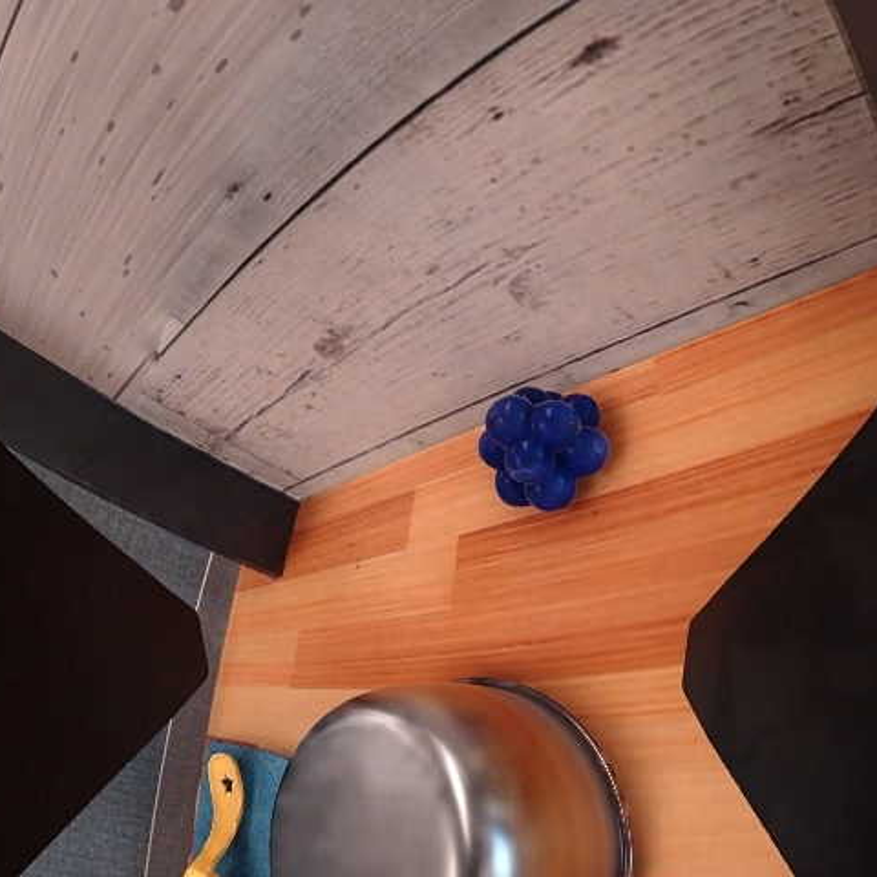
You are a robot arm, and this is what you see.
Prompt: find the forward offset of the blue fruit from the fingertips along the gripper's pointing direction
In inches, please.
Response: The along-axis distance from the fingertips to the blue fruit works out to 4.3 in.

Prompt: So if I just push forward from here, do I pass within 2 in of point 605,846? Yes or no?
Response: no

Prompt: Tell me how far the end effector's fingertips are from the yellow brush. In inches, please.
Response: Distance from the claw tips to the yellow brush is estimated at 9.2 in.

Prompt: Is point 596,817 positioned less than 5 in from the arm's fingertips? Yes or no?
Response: yes

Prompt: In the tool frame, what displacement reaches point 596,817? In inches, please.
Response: Measured from the fingertips in the tool frame, point 596,817 lies 1.3 in right, 2.8 in down and 1.6 in forward.

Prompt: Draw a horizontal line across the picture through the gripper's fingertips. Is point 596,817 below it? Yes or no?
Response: Yes.

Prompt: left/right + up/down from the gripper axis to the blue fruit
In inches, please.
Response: Aligning the claw with the blue fruit in the tool frame takes 1.0 in right and 0.8 in up.

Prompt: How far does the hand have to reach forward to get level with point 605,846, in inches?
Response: Moving straight along its axis, the tool tip reaches the level of point 605,846 after 1.4 in.

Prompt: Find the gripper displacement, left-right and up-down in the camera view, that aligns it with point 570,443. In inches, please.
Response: The horizontal and vertical correction to target point 570,443 is 1.3 in right and 0.6 in up.

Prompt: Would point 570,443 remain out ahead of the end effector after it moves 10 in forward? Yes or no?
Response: no

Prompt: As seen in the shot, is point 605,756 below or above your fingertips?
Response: In the shot, point 605,756 is below the fingertips.

